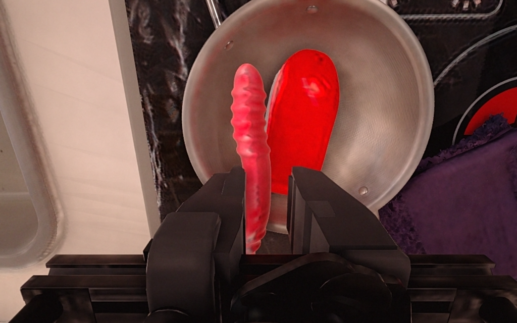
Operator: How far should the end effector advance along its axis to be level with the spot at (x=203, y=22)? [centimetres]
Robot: 4.7 centimetres
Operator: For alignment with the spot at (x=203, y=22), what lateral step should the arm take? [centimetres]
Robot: left: 2.8 centimetres
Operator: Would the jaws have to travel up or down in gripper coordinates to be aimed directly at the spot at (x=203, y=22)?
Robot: up
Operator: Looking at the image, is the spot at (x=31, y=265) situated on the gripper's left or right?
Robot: left
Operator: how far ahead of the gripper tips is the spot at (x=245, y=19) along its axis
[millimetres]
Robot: 15 millimetres
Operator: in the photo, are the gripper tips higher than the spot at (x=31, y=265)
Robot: yes
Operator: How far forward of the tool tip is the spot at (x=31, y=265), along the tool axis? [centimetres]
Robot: 4.8 centimetres
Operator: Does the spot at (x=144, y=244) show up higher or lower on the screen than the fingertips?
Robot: lower
